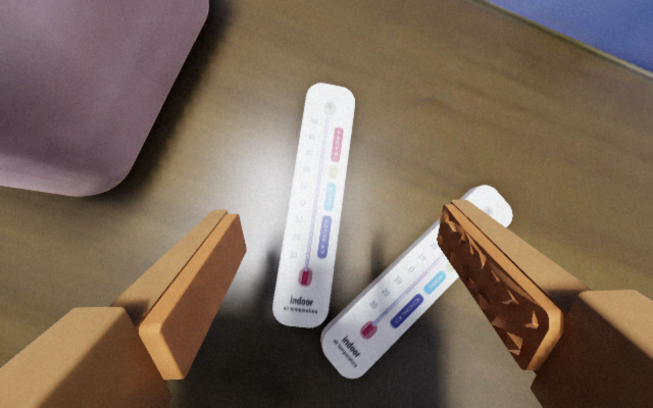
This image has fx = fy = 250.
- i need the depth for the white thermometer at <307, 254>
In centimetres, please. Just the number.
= 14.1
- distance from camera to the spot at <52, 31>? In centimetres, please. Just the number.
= 8.2
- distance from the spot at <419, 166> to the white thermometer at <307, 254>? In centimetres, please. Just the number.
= 9.2
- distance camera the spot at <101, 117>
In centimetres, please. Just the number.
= 11.0
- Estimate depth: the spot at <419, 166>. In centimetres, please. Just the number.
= 16.6
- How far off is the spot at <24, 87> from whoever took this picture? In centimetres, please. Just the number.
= 8.0
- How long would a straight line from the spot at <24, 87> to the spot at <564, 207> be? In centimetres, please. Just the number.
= 27.9
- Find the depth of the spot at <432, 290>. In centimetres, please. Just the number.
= 14.7
